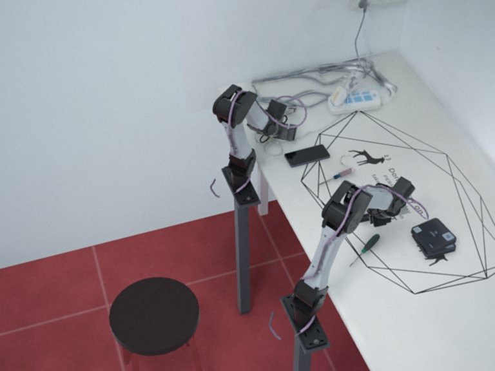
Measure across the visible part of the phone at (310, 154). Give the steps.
Physical size ≈ 16.3 cm
Edge pixels: (286, 161), (327, 150)
Size in the image = √((327 - 286)² + (161 - 150)²) = 42 px
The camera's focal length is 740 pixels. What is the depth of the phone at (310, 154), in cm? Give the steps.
Depth = focal length × physical size / size in the image = 740 × 16.3 / 42 = 287.2 cm
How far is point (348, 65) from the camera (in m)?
3.103
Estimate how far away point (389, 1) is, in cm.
299.4
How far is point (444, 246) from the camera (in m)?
2.380
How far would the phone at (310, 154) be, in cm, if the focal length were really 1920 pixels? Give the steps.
Depth = focal length × physical size / size in the image = 1920 × 16.3 / 42 = 745.1 cm
